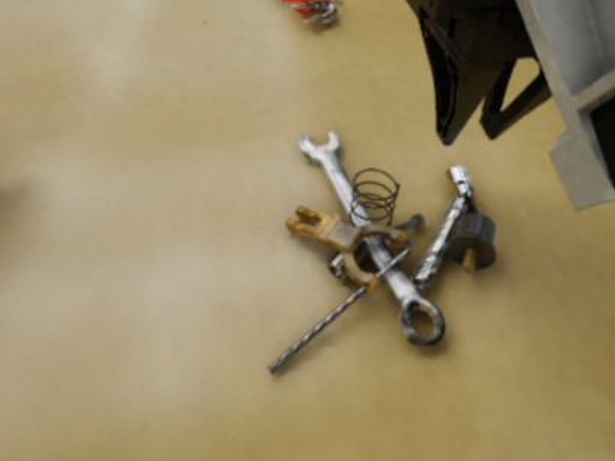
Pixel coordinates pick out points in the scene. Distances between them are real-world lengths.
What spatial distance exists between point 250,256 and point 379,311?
0.082 meters

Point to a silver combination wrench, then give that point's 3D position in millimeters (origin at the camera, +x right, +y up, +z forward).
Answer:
[410, 294], at (58, -33, 193)

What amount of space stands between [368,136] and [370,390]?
0.184 m

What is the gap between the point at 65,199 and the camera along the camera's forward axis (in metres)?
0.265

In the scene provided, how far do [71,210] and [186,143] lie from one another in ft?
0.267

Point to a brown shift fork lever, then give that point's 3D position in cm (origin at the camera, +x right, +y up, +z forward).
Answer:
[347, 238], at (2.6, -0.3, 20.3)

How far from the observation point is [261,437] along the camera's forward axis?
0.581 feet

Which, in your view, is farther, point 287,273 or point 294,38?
point 294,38

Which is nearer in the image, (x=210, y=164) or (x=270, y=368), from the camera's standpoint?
(x=270, y=368)

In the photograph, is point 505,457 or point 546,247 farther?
point 546,247

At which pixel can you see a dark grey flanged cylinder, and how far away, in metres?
[477,256], 0.204 metres

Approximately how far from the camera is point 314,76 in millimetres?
335

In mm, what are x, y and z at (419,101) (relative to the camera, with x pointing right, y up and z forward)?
(104, 116, 306)

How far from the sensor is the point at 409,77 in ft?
1.077

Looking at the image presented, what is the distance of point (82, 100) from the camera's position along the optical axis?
0.326 m

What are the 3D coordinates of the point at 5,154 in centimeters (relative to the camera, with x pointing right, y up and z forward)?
(-19.9, 5.5, 29.3)

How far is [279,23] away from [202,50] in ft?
0.300

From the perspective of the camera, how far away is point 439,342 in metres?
0.190

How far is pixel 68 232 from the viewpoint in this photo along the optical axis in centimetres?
25.0

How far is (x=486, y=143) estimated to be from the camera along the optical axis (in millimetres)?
272
